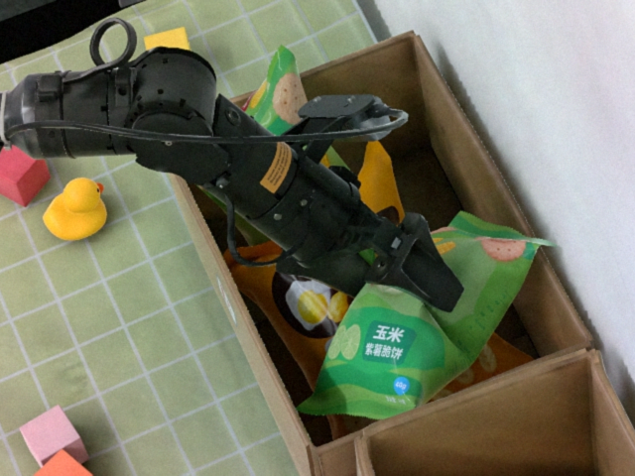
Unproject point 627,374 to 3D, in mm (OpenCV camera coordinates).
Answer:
(208, 91, 1644)

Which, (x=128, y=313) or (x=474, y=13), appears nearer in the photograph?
(x=474, y=13)

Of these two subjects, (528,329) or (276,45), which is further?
(276,45)

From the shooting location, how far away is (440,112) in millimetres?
1854

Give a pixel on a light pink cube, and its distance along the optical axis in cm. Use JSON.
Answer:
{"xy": [43, 437], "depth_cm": 181.7}

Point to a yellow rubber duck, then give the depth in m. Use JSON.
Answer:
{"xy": [77, 202], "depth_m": 1.928}

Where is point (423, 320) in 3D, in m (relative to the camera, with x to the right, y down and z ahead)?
(0.072, 0.057, 1.676)

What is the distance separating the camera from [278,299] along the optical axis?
1.784m

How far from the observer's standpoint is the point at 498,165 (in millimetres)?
1805

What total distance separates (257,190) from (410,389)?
171 millimetres

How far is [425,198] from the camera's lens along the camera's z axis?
192.5 centimetres

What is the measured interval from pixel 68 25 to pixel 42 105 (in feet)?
4.693

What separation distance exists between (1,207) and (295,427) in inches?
16.45

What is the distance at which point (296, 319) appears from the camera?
1779 millimetres

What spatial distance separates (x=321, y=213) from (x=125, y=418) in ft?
0.998

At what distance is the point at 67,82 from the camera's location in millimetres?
1592

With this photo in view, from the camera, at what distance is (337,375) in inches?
67.82

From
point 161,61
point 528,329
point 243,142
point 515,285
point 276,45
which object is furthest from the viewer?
point 276,45

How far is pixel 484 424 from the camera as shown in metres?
1.663
